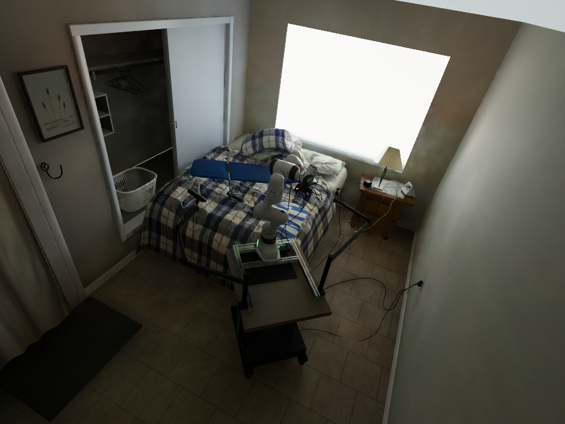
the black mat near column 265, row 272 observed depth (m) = 2.26
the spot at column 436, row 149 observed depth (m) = 3.56
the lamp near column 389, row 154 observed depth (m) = 3.40
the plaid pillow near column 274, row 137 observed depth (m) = 3.63
